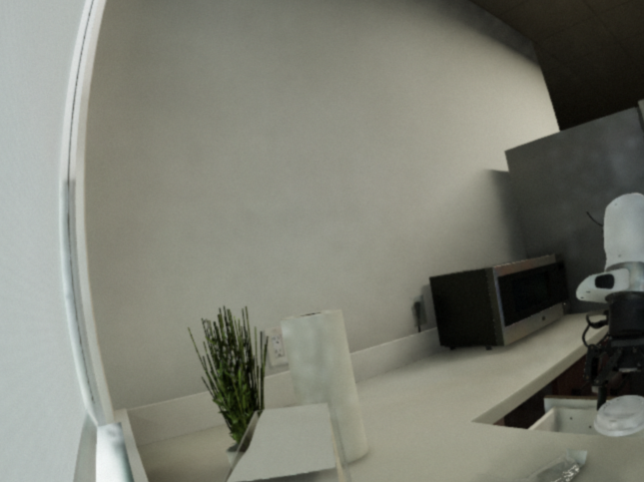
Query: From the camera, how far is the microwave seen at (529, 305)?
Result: The microwave seen at (529, 305) sits about 4.3 ft away.
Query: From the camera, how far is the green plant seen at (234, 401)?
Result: The green plant seen at (234, 401) sits about 2.0 ft away.
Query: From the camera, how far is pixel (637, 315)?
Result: Pixel (637, 315) sits about 1.4 ft away.
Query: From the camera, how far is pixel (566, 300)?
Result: Pixel (566, 300) sits about 4.9 ft away.
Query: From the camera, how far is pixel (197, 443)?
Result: Pixel (197, 443) sits about 2.8 ft away.
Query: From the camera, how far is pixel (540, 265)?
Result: Pixel (540, 265) sits about 4.6 ft away.
